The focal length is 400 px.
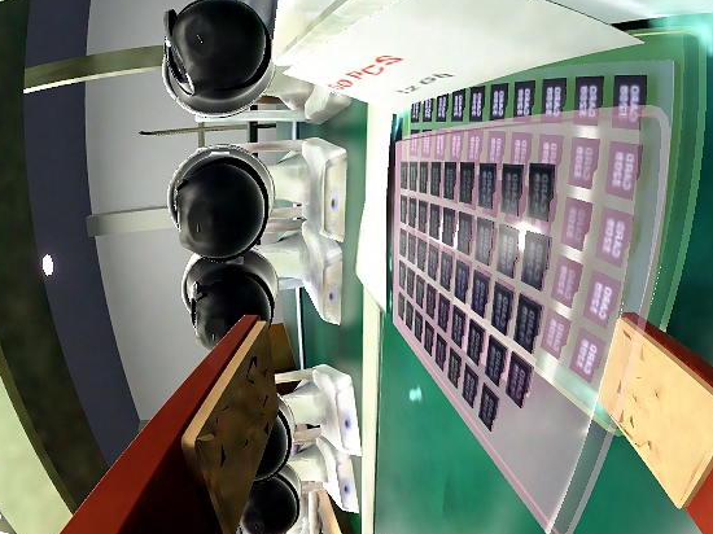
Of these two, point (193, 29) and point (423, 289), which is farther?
point (193, 29)

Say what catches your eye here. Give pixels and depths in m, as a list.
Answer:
- small dark card [528, 332]: 0.098 m

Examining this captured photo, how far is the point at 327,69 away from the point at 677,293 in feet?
0.510

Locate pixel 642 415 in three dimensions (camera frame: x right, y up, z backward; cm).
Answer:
(5.7, -2.9, -6.2)

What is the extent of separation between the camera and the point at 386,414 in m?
0.304

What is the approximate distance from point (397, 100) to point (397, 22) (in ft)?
0.393

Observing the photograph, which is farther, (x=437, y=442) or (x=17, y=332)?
(x=17, y=332)

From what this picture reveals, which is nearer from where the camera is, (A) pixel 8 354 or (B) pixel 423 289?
(B) pixel 423 289

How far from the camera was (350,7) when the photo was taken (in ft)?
0.248

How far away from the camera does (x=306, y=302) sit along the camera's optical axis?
67.7 cm

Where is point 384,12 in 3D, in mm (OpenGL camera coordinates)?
(5, 54, -73)

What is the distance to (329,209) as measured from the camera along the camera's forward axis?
1.246 ft

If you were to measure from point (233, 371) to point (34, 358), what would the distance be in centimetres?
68.9

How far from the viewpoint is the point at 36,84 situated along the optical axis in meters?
0.475

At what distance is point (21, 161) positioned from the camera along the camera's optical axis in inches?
19.32

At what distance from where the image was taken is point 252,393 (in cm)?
6.8

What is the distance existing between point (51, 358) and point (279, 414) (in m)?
0.506

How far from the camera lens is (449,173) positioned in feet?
0.471
